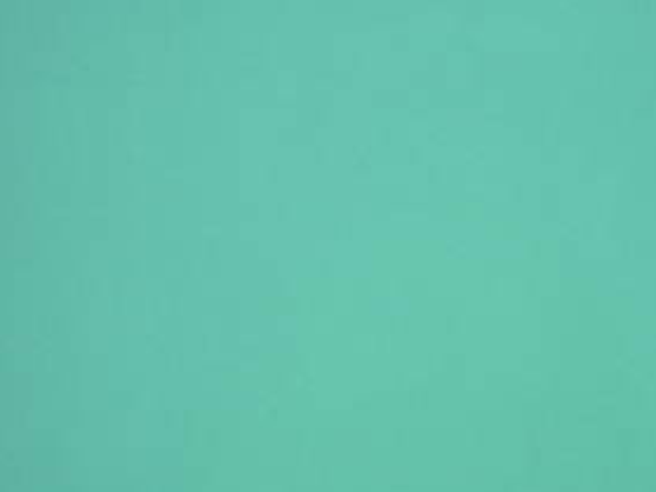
> Pixel (431, 116) is how far from the camera?
8.6 cm
> Compute the depth of pixel (384, 351) in camera coordinates.
8.7 cm
> How much distance separates the camera from pixel (102, 1)?
8.7 cm
